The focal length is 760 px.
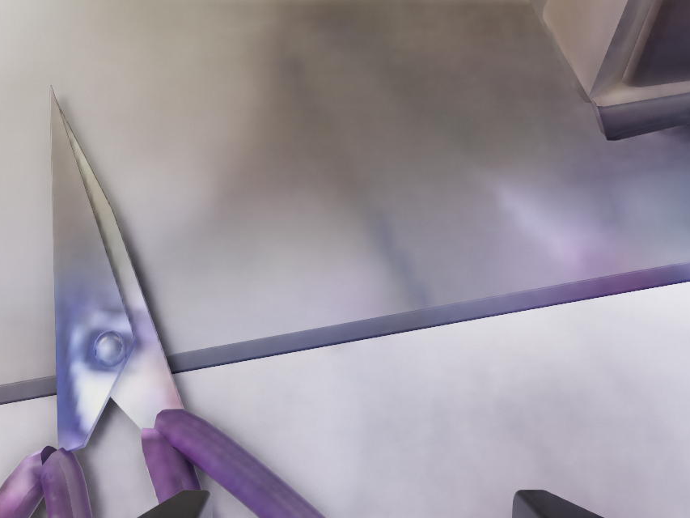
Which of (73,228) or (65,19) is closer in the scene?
(73,228)

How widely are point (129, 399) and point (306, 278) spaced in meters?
0.050

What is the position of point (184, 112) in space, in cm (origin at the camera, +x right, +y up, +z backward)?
(-4.2, 3.8, -19.8)

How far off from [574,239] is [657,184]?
2.5cm

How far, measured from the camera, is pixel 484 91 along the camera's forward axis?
0.642 feet

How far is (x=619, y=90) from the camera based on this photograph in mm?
151

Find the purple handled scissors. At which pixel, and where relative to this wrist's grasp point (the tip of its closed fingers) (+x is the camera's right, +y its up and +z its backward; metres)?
[91, 353], offset (-0.061, 0.016, -0.068)

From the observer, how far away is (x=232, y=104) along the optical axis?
0.198 metres

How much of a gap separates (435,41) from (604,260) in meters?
0.071

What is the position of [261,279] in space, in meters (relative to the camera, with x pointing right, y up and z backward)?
(-0.020, -0.005, -0.184)

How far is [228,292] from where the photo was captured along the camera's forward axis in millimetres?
183

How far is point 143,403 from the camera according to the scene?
0.565ft

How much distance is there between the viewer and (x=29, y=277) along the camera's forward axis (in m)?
0.187

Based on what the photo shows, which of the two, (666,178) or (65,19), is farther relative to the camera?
(65,19)

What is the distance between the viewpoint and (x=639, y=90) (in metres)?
0.150

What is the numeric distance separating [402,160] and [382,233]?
0.020 metres

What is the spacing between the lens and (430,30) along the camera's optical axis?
7.94 inches

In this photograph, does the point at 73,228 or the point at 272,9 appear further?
the point at 272,9
